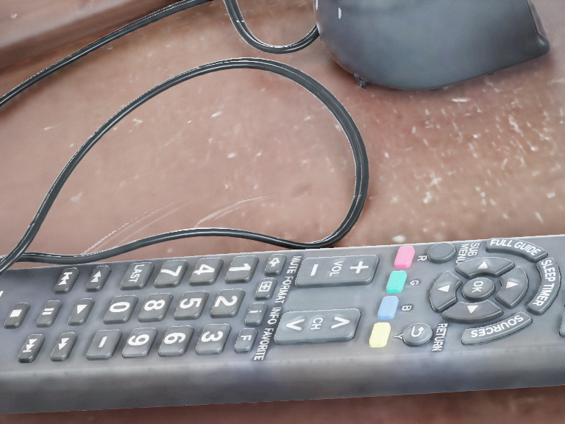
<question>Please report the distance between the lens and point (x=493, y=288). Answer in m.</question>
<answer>I'd say 0.522m.</answer>
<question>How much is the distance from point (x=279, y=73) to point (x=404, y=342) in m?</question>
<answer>About 0.147m.</answer>
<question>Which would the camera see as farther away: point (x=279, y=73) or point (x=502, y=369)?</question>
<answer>I'd go with point (x=279, y=73).</answer>
